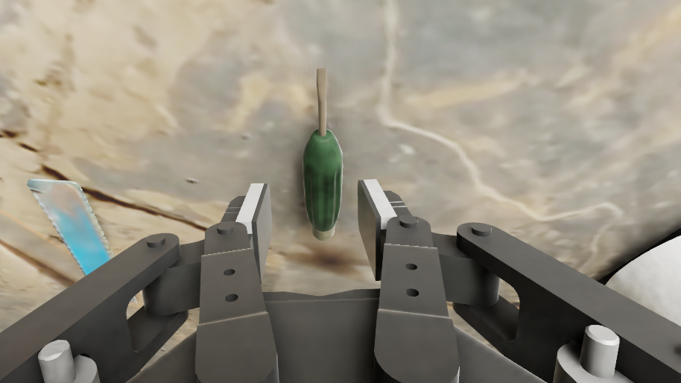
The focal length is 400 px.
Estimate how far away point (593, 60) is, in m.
0.13
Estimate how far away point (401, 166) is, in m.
0.17
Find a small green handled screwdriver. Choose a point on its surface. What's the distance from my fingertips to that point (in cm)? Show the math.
Where the fingertips would meet: at (314, 210), depth ≈ 15.4 cm
Small green handled screwdriver: at (322, 188), depth ≈ 15.9 cm
Forward = object depth - fingertip depth = 15.9 - 15.4 = 0.5 cm
Right of the fingertips ≈ 0.3 cm
Down from the fingertips ≈ -0.8 cm
Straight-line distance = √(forward² + right² + down²) = √(0.5² + 0.3² + (-0.8)²) = 1.0 cm
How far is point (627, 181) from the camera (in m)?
0.18
